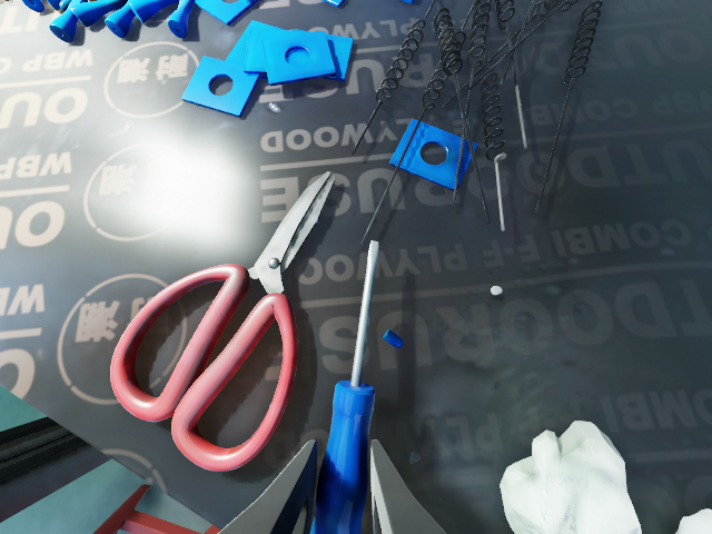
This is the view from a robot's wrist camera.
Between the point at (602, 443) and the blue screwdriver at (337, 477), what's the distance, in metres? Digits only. 0.097
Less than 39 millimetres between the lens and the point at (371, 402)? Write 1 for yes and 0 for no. 0
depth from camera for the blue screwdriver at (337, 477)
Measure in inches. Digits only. 3.0
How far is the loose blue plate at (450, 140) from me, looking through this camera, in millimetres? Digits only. 131
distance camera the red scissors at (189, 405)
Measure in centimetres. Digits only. 9.7
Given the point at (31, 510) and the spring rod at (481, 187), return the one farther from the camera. point at (31, 510)
